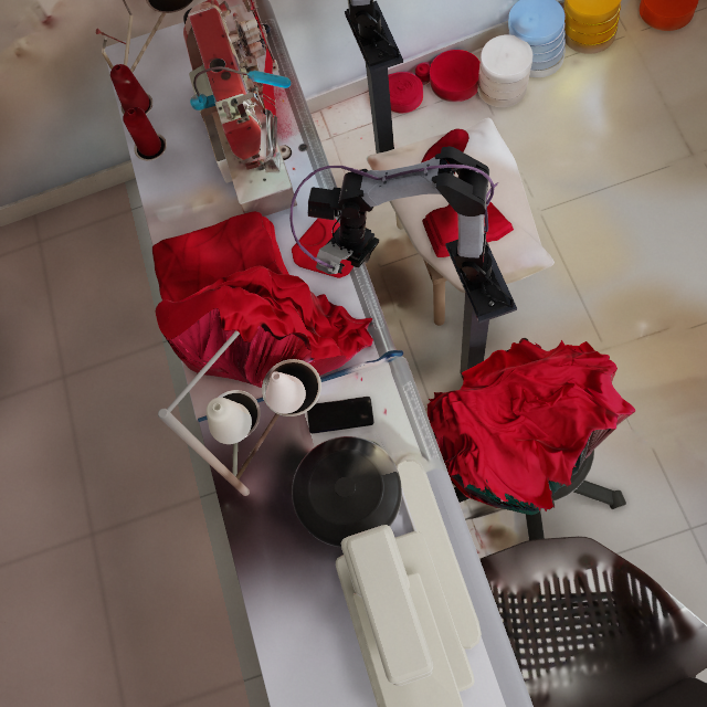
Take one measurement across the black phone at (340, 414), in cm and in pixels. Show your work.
Physical span: about 15.0 cm
Edge pixels: (308, 419), (372, 410)
Apparent span = sqrt((372 - 308)^2 + (419 - 410)^2) = 65 px
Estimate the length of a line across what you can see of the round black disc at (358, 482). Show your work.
Physical span: about 24.3 cm
Edge pixels: (295, 511), (396, 466)
Apparent span = sqrt((396 - 295)^2 + (511 - 466)^2) = 111 px
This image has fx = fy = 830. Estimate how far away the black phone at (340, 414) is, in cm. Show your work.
Distance = focal length * physical span / apparent span = 830 * 15.0 / 65 = 191.5 cm
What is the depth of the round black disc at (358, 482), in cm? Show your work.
Distance = focal length * physical span / apparent span = 830 * 24.3 / 111 = 181.7 cm
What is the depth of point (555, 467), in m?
1.998
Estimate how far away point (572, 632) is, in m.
2.011
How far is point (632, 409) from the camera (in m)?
2.118
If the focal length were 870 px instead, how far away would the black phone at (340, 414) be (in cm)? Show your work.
Distance = focal length * physical span / apparent span = 870 * 15.0 / 65 = 200.8 cm
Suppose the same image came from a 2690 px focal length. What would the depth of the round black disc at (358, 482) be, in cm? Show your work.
Distance = focal length * physical span / apparent span = 2690 * 24.3 / 111 = 588.9 cm
